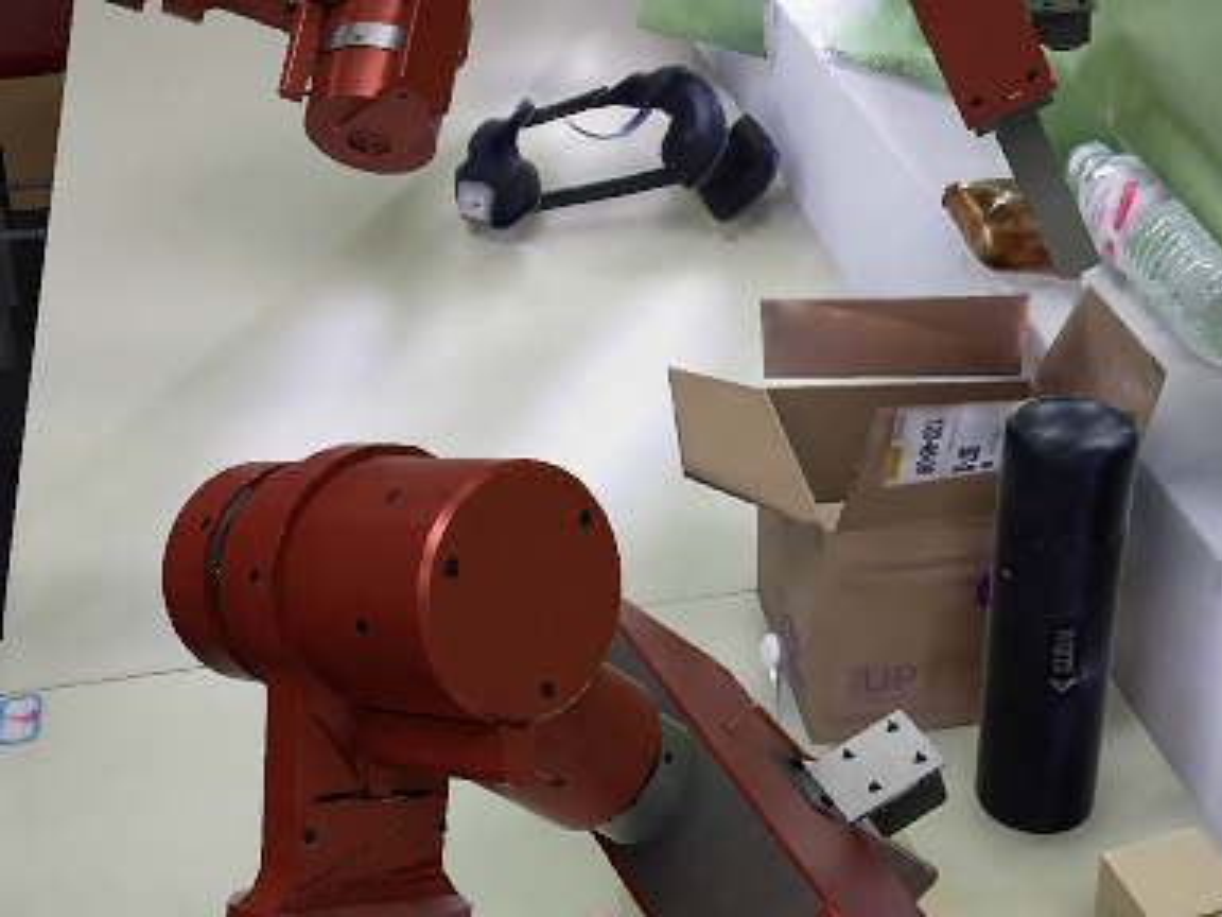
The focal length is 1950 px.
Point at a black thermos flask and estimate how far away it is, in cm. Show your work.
Position in the image: (1042, 724)
Endpoints: (983, 671), (1107, 685)
Size in pixels = √((1107 − 983)² + (685 − 671)²) = 125 px
Real size ≈ 5.9 cm
Distance = focal length × real size ÷ size in pixels = 1950 × 5.9 ÷ 125 = 92.0 cm
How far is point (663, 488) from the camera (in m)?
1.235
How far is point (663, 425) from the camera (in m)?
1.302
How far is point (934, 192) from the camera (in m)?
1.277
